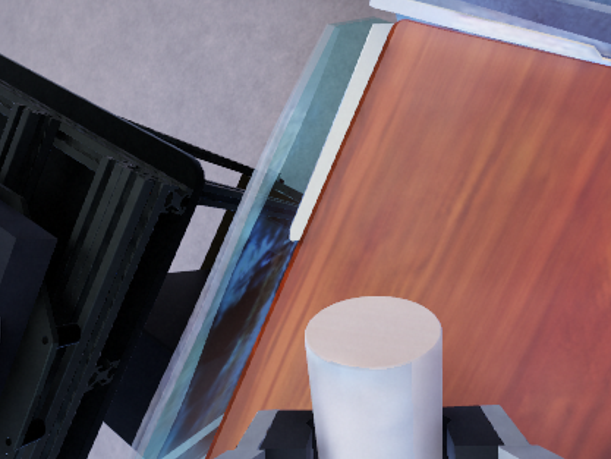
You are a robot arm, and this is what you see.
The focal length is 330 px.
The picture puts the long wooden cylinder at [350, 393] at a depth of 2.3 inches.
Measured from the camera, point [412, 148] is 5.8 inches away.
Looking through the camera, point [402, 242] is about 5.8 inches away.
Between point [550, 85] and point [397, 436], the greater distance from the camera belongs to point [550, 85].
Seen from the camera, point [463, 137] lies at a depth of 5.4 inches.
The estimated depth of point [425, 266] from the camera is 5.6 inches.
The picture puts point [497, 59] at a depth of 5.2 inches.
A string stretched from the long wooden cylinder at [350, 393] to point [412, 148] would measure 4.6 inches.
